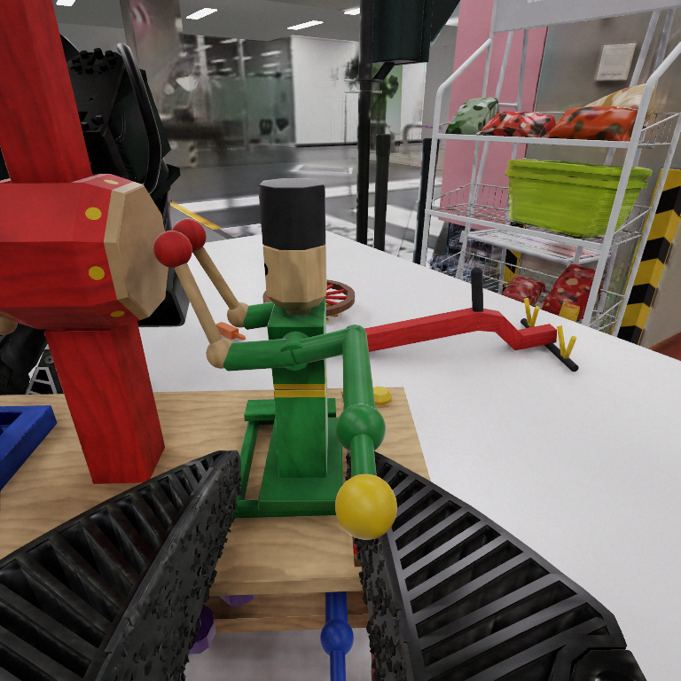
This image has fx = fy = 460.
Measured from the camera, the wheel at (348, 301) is 48.2cm away.
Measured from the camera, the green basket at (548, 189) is 145.2cm away.
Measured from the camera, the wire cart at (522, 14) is 157.2cm away.
